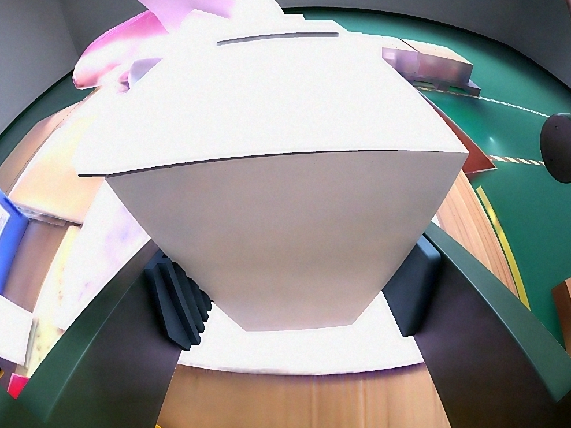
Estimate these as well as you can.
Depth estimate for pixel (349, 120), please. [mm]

30 mm

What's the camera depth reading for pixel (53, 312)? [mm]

133 mm

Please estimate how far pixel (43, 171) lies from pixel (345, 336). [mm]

474 mm

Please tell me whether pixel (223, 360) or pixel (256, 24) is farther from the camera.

pixel (223, 360)

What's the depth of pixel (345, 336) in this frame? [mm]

126 mm

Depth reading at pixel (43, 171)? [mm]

264 mm

